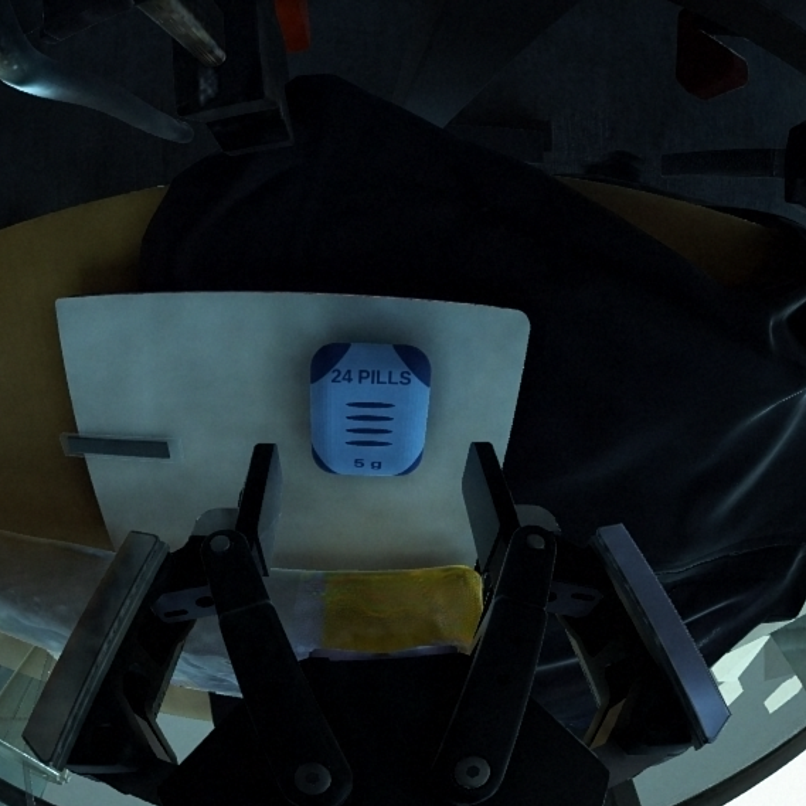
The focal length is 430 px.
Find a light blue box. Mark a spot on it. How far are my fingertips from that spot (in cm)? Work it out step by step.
Where the fingertips would meet: pixel (374, 454), depth ≈ 14.3 cm
Light blue box: pixel (359, 410), depth ≈ 14.8 cm
Ahead = object depth - fingertip depth = 14.8 - 14.3 = 0.5 cm
Right of the fingertips ≈ -0.5 cm
Down from the fingertips ≈ -1.5 cm
Straight-line distance = √(ahead² + right² + down²) = √(0.5² + (-0.5)² + (-1.5)²) = 1.7 cm
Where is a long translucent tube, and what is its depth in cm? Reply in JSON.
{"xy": [31, 581], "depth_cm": 16.7}
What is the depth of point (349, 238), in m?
0.151
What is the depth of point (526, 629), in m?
0.072
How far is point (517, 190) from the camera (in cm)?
13.7
